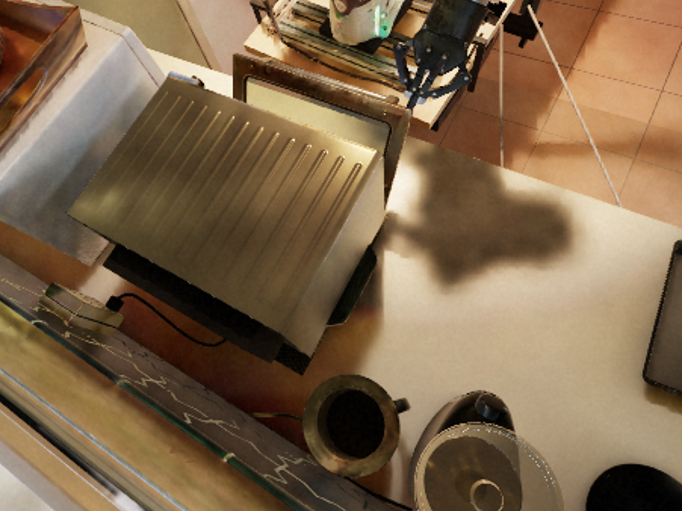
In this image, is the silver toaster oven at [272, 177] over 100 cm away from the camera? Return JSON. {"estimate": false}
Given 100 cm, is pixel [161, 384] nearer the camera than that? Return JSON. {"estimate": true}
depth of the metallic container at [359, 446]
In cm, please. Return JSON. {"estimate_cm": 73.0}
Depth check: is pixel [679, 135] in front of pixel [203, 115] from the camera's point of view? Return JSON. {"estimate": false}
